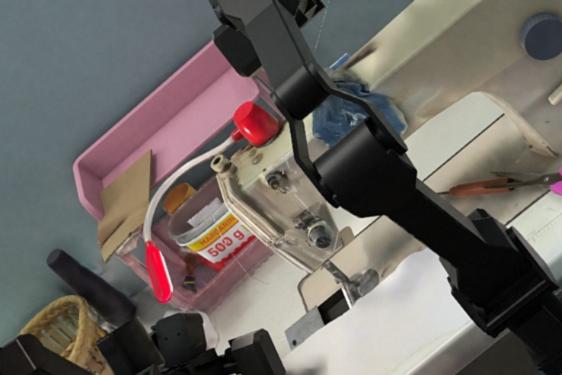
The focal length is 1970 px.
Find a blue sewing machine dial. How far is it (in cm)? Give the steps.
Position in the image: (538, 36)
Edges: (530, 16), (557, 55)
Size in pixels = sqrt((557 - 530)^2 + (55 - 16)^2) = 47 px
True size ≈ 5.2 cm
Distance from the camera = focal length * true size / size in pixels = 1970 * 5.2 / 47 = 218.0 cm
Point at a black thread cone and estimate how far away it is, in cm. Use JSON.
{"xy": [110, 302], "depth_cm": 258.9}
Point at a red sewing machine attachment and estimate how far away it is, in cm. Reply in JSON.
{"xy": [253, 119], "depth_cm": 217.8}
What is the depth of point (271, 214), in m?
2.187
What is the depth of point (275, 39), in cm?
181.0
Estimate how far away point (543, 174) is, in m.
2.182
